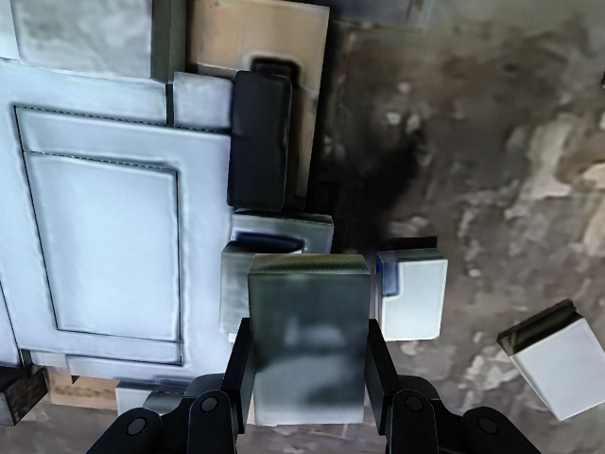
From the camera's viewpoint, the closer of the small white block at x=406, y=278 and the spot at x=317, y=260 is the spot at x=317, y=260.
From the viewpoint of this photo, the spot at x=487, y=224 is 19 centimeters away.
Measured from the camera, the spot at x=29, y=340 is 19 centimeters away.
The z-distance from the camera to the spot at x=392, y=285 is 18 centimeters.
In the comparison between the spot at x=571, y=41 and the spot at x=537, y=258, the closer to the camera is the spot at x=571, y=41.
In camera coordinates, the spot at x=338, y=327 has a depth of 11 centimeters.
